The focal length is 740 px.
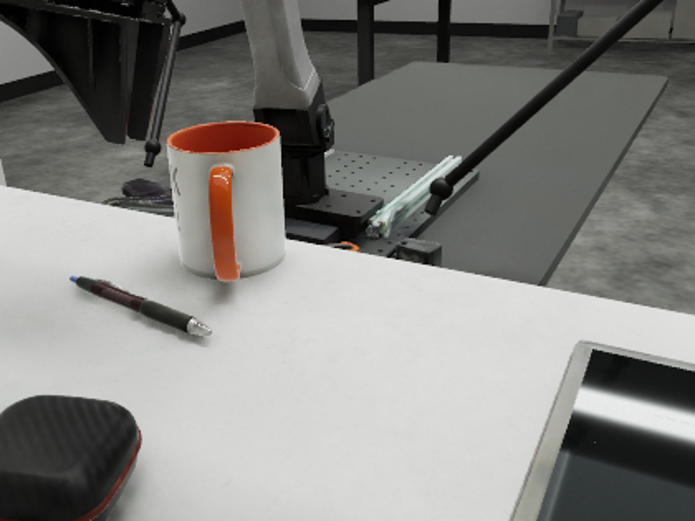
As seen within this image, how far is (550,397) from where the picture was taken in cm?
41.0

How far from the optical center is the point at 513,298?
1.664 ft

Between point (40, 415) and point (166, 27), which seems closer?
point (40, 415)

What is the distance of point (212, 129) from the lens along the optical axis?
0.563 metres

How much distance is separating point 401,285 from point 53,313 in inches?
9.48

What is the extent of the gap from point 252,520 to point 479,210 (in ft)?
2.364

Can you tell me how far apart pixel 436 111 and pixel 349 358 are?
42.79 inches

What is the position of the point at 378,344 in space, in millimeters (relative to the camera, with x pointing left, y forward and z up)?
(-18, 457, -51)

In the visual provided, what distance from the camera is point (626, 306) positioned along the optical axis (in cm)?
49.6

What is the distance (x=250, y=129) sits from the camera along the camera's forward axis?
0.563m

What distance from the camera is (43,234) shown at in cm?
61.7

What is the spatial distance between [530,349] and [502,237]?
480 millimetres

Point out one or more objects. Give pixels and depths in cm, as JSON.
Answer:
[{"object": "dark red pen", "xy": [105, 291], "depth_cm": 50.2}]

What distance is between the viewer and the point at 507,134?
2.502ft

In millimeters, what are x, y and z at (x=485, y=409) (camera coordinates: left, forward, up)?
(-72, 401, -77)

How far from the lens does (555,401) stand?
40.0 cm

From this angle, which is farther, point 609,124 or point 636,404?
point 609,124

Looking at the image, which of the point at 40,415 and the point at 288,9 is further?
the point at 288,9
